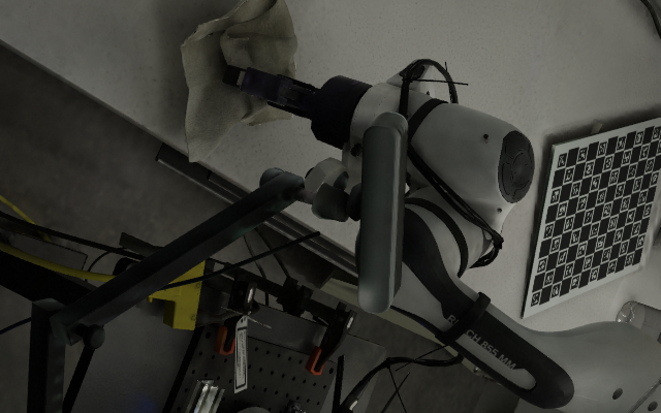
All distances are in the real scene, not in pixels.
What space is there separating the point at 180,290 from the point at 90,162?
100.4cm

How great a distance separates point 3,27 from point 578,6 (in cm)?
104.9

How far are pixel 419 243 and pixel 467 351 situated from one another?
120mm

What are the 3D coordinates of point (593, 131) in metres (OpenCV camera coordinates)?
(0.431, -0.123, 2.178)

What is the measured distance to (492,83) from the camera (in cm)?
192.9

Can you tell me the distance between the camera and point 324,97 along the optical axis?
4.523ft

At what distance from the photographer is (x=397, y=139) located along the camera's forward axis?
1.117 metres

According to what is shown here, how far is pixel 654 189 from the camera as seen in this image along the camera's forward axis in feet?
7.800

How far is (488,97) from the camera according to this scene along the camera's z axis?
1.931 m

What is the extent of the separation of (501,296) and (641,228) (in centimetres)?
41.6

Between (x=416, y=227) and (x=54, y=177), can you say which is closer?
(x=416, y=227)

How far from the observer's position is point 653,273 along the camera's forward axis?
2504 mm

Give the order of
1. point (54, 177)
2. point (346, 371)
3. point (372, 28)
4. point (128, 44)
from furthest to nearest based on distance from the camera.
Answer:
point (54, 177) > point (346, 371) > point (372, 28) > point (128, 44)

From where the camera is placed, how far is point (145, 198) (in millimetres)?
2670

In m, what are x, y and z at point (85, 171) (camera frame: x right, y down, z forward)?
(-0.468, -0.066, 2.535)

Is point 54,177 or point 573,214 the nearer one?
point 573,214

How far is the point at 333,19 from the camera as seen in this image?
1.632 meters
